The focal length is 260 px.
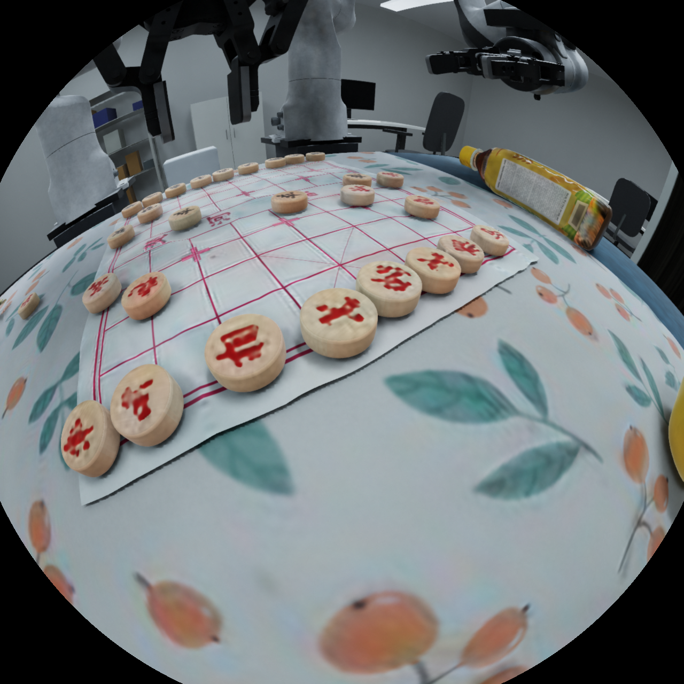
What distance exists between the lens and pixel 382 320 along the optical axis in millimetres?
93

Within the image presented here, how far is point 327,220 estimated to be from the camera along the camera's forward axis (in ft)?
0.472

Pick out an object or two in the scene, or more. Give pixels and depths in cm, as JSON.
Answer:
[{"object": "red elephant chess disc", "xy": [239, 343], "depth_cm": 7.1}, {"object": "wooden chess piece red soldier", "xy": [351, 194], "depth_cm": 15.6}, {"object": "wooden xiangqi disc", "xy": [344, 327], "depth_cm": 7.6}, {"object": "tea drink bottle", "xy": [580, 209], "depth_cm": 15.4}, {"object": "wooden chess piece black soldier", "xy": [297, 199], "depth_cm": 14.7}]

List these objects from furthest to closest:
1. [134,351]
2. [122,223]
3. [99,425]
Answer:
[122,223], [134,351], [99,425]

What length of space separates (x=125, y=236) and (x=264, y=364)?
0.184m

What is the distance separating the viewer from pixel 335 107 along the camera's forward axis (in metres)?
0.373

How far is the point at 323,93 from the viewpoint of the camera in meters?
0.338

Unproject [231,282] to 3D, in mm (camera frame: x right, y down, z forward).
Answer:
(-48, -26, 105)

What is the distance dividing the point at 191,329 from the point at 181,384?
2.4cm

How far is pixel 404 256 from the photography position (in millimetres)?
122

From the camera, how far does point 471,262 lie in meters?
0.107

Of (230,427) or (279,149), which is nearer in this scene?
(230,427)

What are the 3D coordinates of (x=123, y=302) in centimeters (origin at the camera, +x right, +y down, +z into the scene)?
(-9.5, -1.7, 8.4)

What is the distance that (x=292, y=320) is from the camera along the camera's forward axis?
92mm

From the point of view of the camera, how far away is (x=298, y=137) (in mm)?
402

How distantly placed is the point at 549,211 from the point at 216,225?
1.016 feet

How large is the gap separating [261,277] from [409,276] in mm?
62

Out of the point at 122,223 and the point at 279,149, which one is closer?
the point at 122,223
